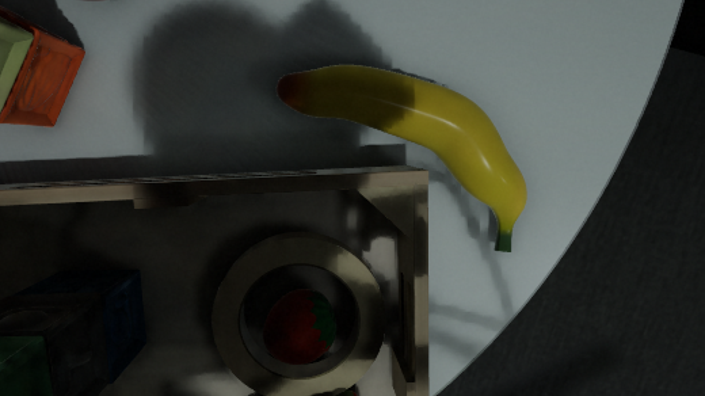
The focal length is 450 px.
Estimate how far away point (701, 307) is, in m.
1.11
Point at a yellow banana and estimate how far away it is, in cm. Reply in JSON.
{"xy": [429, 128], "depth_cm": 25.8}
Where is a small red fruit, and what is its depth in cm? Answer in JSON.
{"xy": [292, 323], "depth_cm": 26.7}
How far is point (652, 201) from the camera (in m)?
1.06
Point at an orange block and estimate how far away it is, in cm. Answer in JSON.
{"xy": [39, 90], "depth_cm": 25.5}
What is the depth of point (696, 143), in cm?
103.4
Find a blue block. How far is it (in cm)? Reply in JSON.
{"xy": [122, 307], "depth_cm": 27.9}
